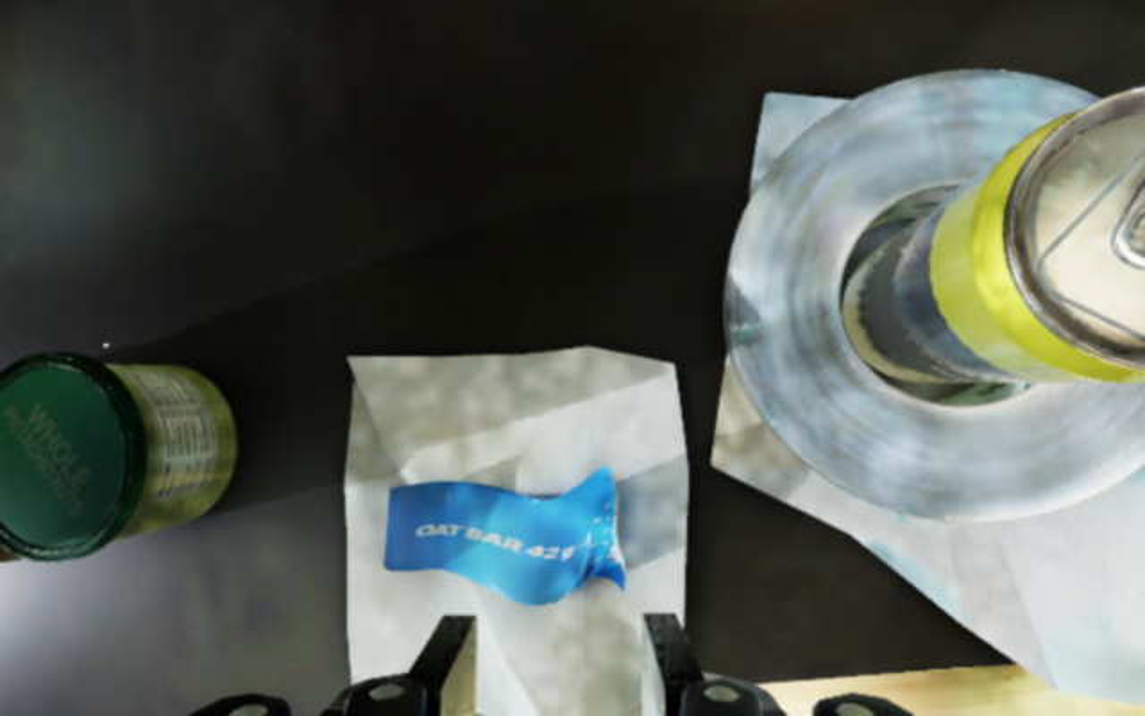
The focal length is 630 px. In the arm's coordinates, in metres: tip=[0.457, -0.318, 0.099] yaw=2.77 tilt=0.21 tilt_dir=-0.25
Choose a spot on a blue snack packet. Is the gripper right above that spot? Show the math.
Blue snack packet: at (462, 514)
Going straight down, the gripper lands at: (628, 523)
Error right in the image ≈ -0.075 m
Error up in the image ≈ 0.002 m
Image right, in the arm's axes = (cos(yaw), sin(yaw)) = (cos(2.77), sin(2.77)) = (-0.932, 0.363)
Image up, in the arm's axes = (-sin(yaw), cos(yaw)) = (-0.363, -0.932)
Move = error right × image right + error up × image up = -0.075 × (-0.932, 0.363) + 0.002 × (-0.363, -0.932) = (0.069, -0.029) m
Target = tip + move = (0.457, -0.318) + (0.069, -0.029) = (0.526, -0.347) m
Length of the move = √(0.069² + (-0.029)²) = 0.075 m
Lined up (within 0.02 m)? 0.075 ≥ 0.02, so no
